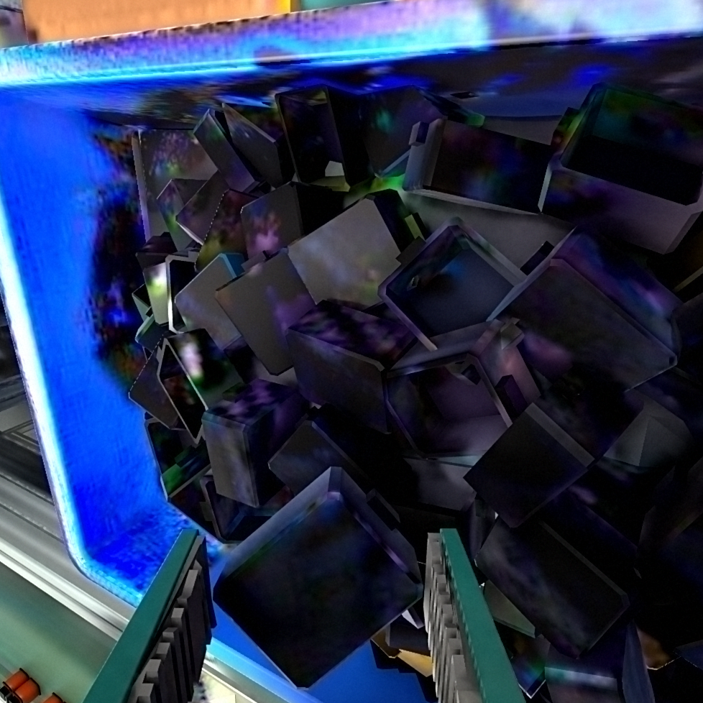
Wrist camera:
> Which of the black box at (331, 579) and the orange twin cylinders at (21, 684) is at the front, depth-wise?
The black box.
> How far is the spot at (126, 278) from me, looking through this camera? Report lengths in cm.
About 36.9 centimetres.
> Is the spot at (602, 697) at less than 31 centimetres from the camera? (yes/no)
Yes.
